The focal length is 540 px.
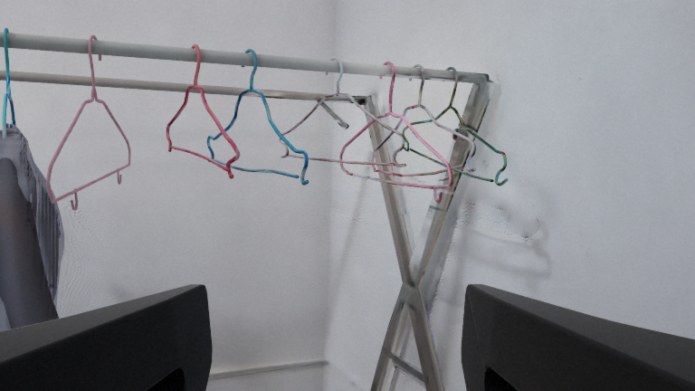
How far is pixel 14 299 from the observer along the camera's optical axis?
0.63 meters

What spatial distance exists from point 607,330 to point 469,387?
0.131ft

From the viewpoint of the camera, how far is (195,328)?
8.1 cm

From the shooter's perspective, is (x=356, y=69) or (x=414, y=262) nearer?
(x=356, y=69)

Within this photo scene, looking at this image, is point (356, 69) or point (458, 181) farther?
point (458, 181)

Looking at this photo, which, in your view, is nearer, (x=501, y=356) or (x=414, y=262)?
(x=501, y=356)

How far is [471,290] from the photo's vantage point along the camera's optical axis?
84 mm

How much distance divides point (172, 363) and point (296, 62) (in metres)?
0.89

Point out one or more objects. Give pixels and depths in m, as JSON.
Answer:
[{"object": "pinkish red hanger", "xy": [170, 122], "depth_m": 1.002}, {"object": "pink clothes hanger", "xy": [73, 123], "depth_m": 0.708}, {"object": "metal clothes rack", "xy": [388, 352], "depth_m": 1.452}]

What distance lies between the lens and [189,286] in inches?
3.28

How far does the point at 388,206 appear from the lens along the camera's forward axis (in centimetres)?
144.6

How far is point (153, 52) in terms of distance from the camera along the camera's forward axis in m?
0.83

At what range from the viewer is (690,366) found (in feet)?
0.12

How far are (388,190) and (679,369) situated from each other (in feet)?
4.62

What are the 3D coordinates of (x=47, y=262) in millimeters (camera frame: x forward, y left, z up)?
(745, 411, -92)

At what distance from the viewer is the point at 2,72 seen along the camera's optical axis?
115.4 centimetres

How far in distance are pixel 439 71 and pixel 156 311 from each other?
3.410 ft

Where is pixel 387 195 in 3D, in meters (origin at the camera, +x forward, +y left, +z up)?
(1.449, -0.107, -0.001)
